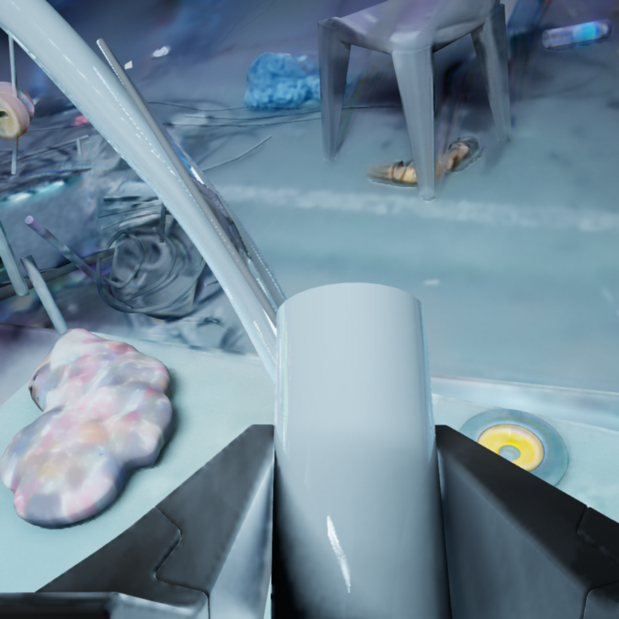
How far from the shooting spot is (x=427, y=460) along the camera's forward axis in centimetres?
9.0

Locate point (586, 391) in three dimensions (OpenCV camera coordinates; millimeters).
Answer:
(417, 123, 1001)

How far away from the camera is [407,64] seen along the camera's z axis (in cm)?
162.7

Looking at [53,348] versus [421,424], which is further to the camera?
[53,348]

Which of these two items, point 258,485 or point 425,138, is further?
point 425,138

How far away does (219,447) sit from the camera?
0.556 m

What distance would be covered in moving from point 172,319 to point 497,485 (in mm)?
1530

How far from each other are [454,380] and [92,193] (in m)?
1.305

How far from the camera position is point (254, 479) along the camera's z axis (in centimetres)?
8.4

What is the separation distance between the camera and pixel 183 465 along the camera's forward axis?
1.786ft

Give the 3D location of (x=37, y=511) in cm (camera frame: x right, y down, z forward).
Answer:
(-20.0, 14.9, 48.9)

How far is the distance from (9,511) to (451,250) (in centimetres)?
132.4

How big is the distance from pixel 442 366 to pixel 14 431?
91.2 centimetres

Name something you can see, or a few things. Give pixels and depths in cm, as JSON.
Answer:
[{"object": "mottled pink cloth", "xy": [101, 399], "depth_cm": 55.3}]

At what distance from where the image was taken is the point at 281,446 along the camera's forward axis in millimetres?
93

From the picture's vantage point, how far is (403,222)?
179.6cm

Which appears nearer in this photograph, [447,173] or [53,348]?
[53,348]

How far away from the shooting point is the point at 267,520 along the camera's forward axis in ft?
0.298
